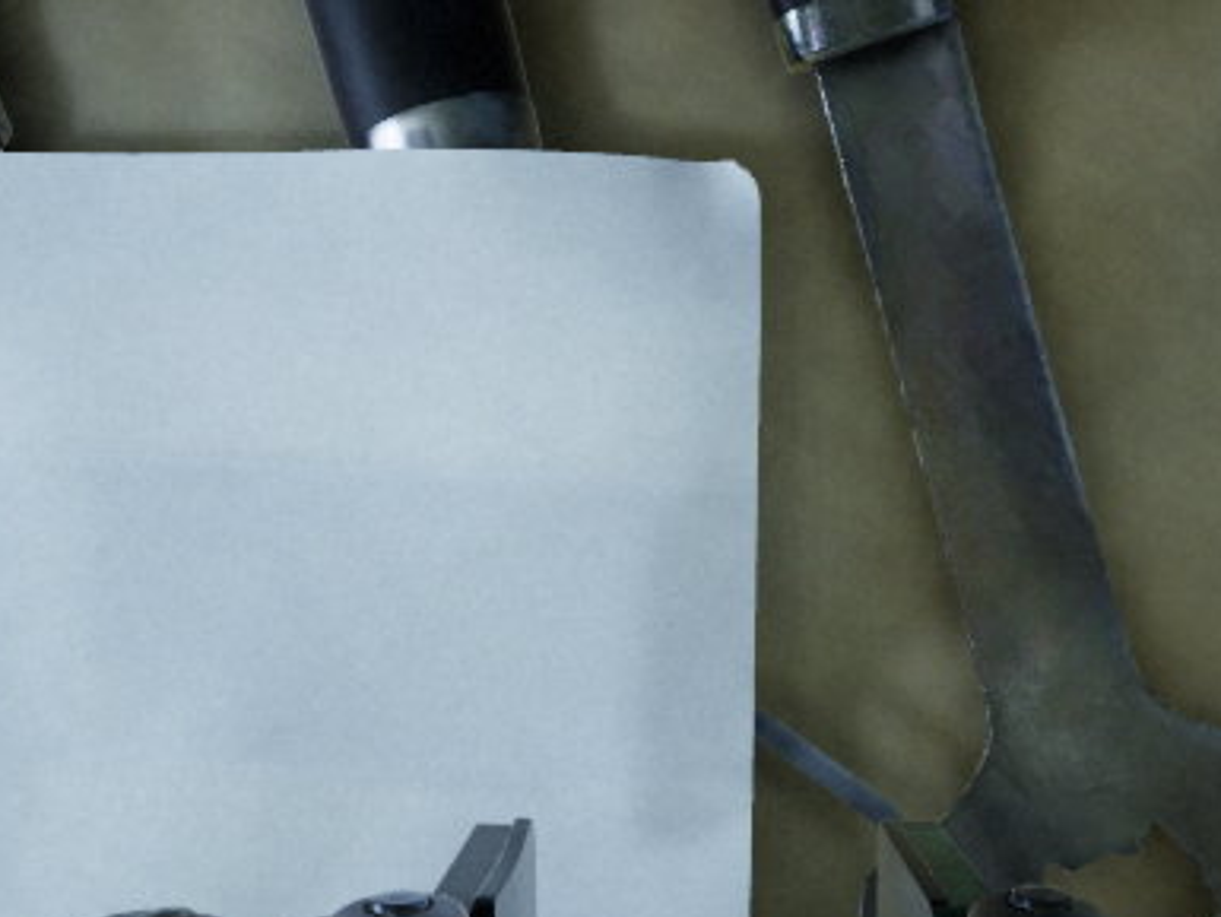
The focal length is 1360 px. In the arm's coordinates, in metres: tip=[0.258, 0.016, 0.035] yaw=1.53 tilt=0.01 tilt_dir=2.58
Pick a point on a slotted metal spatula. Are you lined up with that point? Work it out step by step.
Slotted metal spatula: pixel (1086, 791)
Going straight down, the gripper lands at: (701, 846)
Error right in the picture ≈ 0.064 m
Error up in the picture ≈ 0.001 m
Picture right, in the arm's axes = (cos(yaw), sin(yaw)) = (cos(1.53), sin(1.53)) = (0.041, 0.999)
Picture up, in the arm's axes = (-sin(yaw), cos(yaw)) = (-0.999, 0.041)
Move = error right * picture right + error up * picture up = 0.064 * (0.041, 0.999) + 0.001 * (-0.999, 0.041) = (0.002, 0.064) m
New position = tip + move = (0.258, 0.016) + (0.002, 0.064) = (0.260, 0.080) m
Length of the move = sqrt(0.002^2 + 0.064^2) = 0.064 m
Lined up (within 0.02 m)? 0.064 >= 0.02, so no
